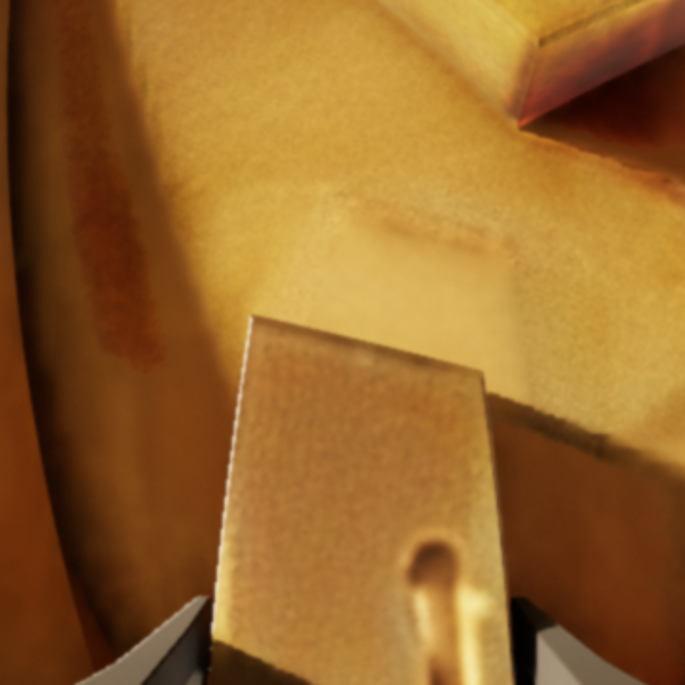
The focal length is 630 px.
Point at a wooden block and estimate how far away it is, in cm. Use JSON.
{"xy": [351, 587], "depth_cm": 10.2}
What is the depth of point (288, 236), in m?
0.150
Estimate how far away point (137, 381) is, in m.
0.156
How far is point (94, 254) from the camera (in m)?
0.156
